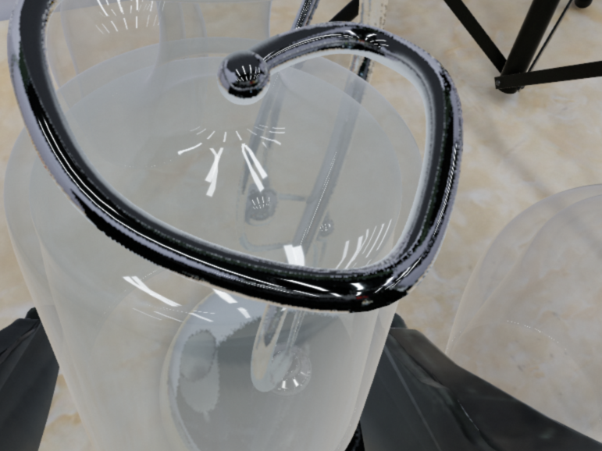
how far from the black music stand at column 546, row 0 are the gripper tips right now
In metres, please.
Approximately 0.442 meters.

